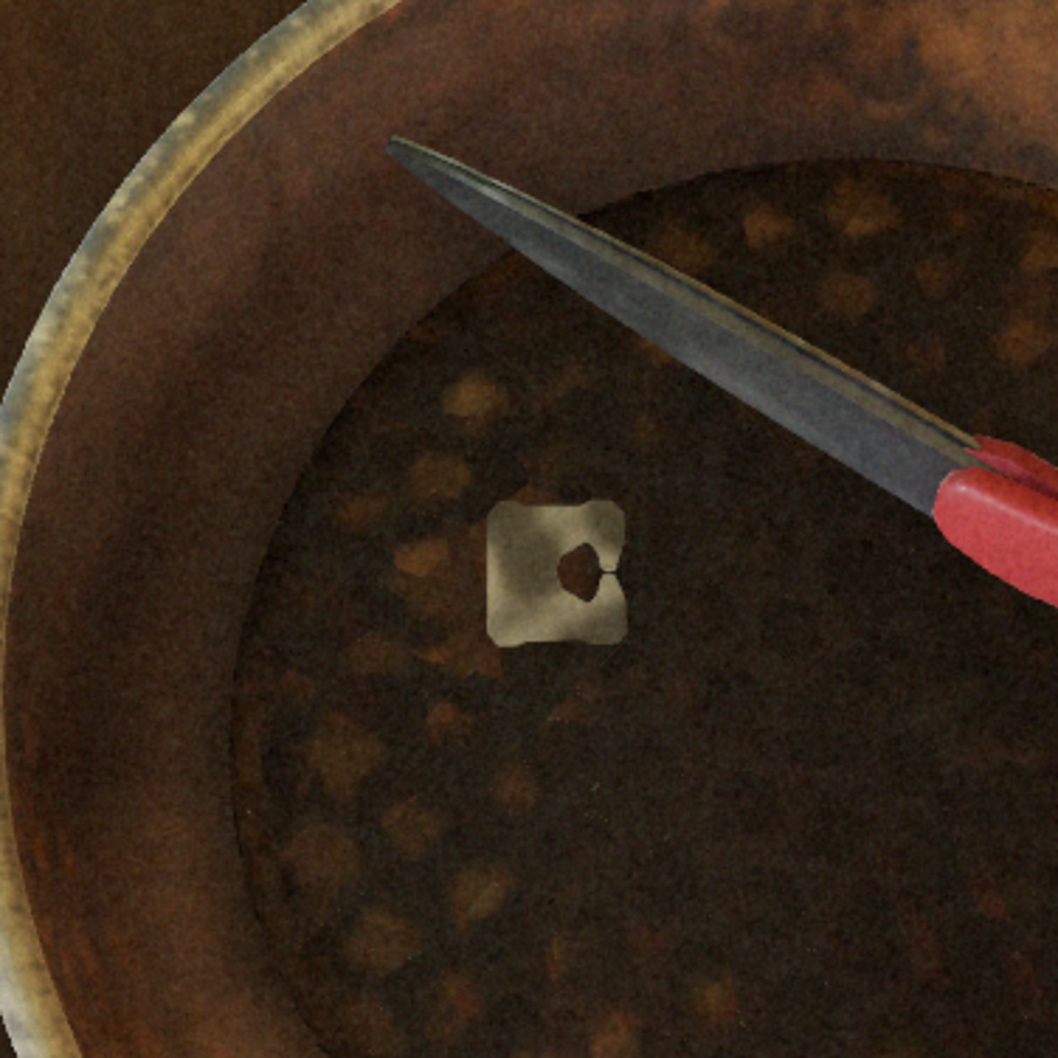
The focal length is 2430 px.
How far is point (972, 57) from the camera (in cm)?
39.6
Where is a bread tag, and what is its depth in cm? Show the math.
Position in the image: (530, 533)
Edges: (557, 507), (557, 641)
Size in pixels = 641 - 507 = 134 px
True size ≈ 2.1 cm
Depth = focal length * true size / size in pixels = 2430 * 2.1 / 134 = 38.1 cm
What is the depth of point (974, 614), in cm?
37.0
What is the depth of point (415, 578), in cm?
38.0
